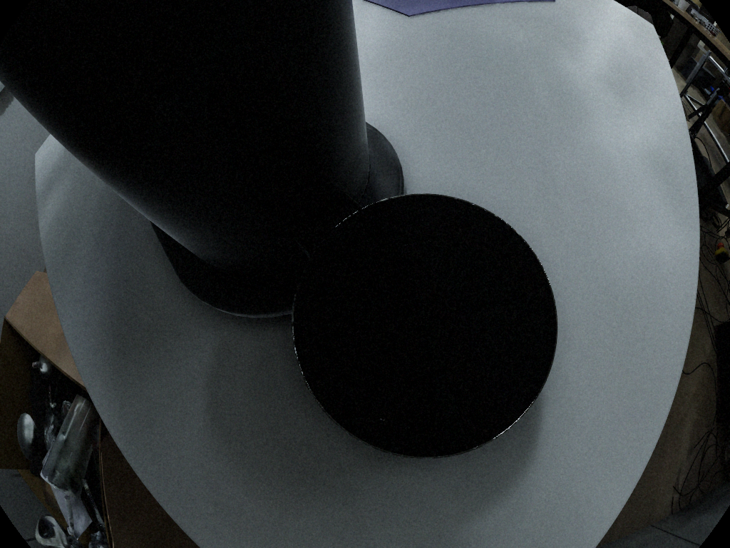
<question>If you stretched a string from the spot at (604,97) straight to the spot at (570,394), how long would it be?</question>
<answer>About 10.1 inches apart.</answer>
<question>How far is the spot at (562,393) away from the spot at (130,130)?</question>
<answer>About 6.8 inches.</answer>
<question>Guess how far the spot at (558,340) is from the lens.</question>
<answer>Roughly 4.6 inches.</answer>
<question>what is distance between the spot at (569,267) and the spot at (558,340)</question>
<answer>Around 1.5 inches.</answer>
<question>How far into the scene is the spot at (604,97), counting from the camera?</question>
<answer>Roughly 6.8 inches.</answer>
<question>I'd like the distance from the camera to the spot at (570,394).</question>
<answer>4.2 inches.</answer>
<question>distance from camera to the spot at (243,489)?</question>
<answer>4.1 inches from the camera.</answer>
